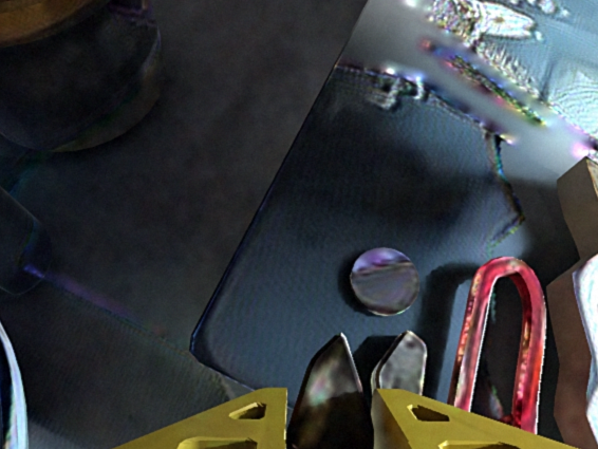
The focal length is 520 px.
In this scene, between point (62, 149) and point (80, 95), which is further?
point (62, 149)

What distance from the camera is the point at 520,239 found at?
171 mm

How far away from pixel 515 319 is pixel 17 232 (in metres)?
0.202

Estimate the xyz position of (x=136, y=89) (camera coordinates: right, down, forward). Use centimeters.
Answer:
(-8.8, -7.3, 27.4)

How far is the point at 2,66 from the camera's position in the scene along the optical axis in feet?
0.711

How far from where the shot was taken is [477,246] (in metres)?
0.169

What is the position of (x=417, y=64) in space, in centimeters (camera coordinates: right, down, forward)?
(4.4, -6.0, 19.7)

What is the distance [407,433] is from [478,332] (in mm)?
75

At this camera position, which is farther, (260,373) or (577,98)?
(577,98)

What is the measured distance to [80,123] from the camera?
0.866 ft

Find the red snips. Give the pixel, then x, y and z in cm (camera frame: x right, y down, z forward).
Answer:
(528, 298), at (6.5, 2.1, 15.3)

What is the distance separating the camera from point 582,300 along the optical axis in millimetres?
147

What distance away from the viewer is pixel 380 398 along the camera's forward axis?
0.093 meters

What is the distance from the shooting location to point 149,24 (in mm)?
263

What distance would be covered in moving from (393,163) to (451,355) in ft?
0.212

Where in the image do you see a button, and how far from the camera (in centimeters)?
(392, 285), 15.8 centimeters

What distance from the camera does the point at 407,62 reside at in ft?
0.646

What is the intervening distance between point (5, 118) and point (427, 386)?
236 mm

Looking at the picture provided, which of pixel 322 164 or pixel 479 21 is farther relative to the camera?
pixel 479 21
